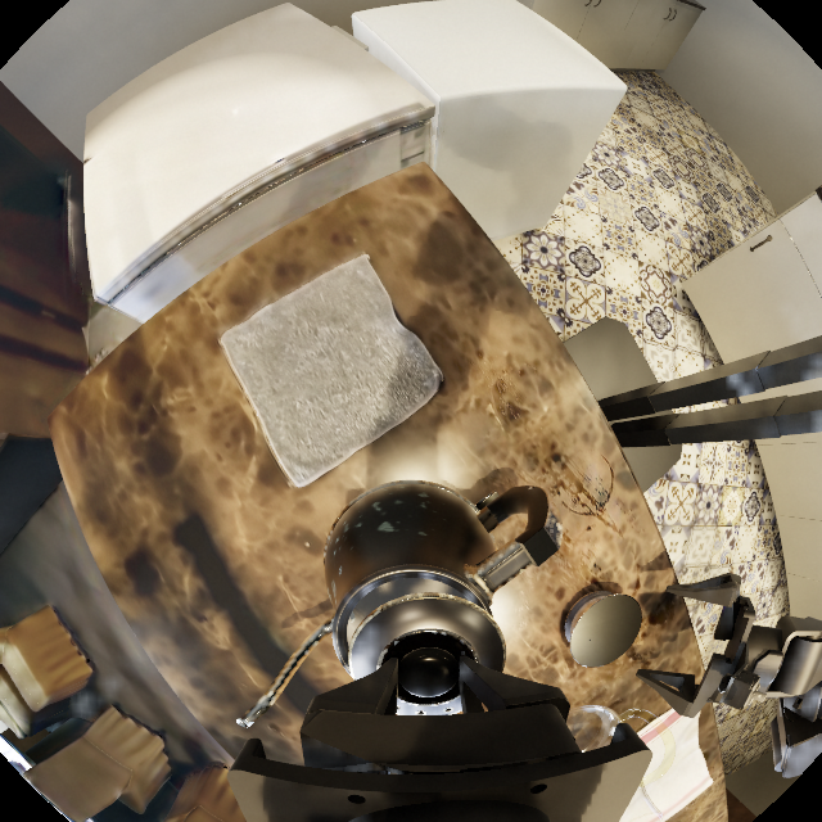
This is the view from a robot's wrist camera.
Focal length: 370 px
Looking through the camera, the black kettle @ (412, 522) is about 0.247 metres away.
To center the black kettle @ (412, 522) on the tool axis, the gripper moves 0.007 metres left and 0.055 metres up.
